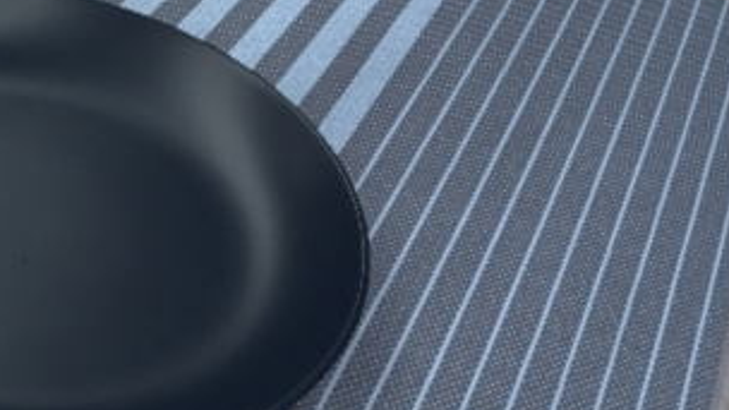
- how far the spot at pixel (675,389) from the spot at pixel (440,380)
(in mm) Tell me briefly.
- About 82 millimetres apart.
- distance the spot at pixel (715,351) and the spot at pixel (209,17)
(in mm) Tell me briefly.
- Close to 225 millimetres.
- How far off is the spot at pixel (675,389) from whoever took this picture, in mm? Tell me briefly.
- Estimated at 478 millimetres.
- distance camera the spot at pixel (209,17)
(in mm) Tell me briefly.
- Somewhere near 564 millimetres.
